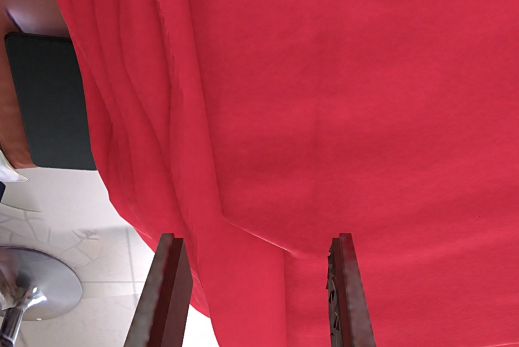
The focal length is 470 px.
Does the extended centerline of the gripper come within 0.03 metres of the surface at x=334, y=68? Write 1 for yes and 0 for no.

0

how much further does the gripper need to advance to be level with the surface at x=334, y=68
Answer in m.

0.050 metres

